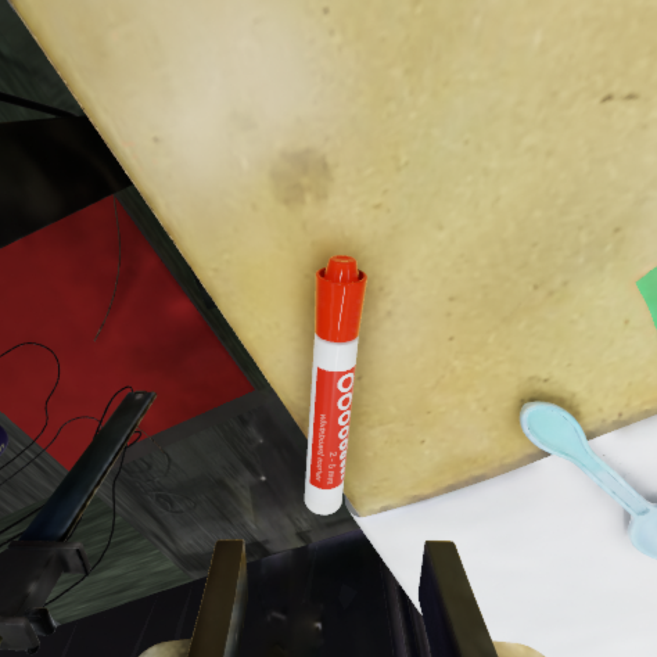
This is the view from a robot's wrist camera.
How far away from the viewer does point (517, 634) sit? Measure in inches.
11.3
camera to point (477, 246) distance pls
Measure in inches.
6.5
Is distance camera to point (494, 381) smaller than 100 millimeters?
no
